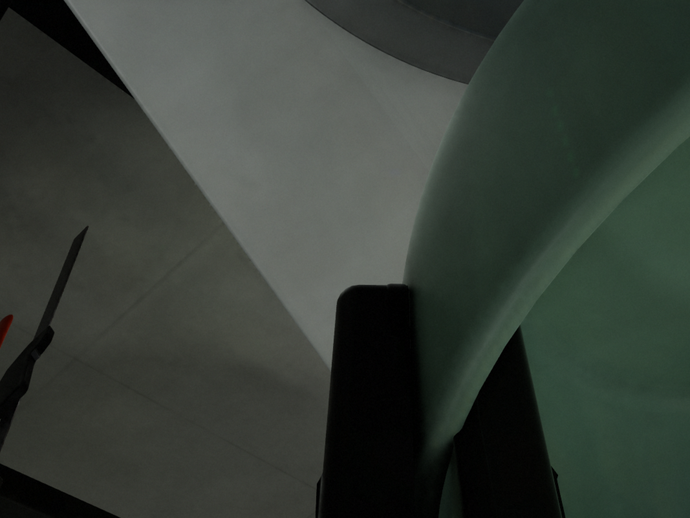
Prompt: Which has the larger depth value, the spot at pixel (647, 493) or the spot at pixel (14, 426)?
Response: the spot at pixel (14, 426)

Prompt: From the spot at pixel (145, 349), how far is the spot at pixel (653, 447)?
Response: 136.6 centimeters

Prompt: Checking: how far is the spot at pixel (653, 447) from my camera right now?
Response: 13.3 centimeters

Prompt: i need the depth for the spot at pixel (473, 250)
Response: 6.2 centimeters

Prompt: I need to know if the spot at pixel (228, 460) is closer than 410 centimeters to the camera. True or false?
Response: true

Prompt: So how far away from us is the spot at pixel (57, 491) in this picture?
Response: 49.5 centimeters

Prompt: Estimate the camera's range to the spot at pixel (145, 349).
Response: 143.9 centimeters

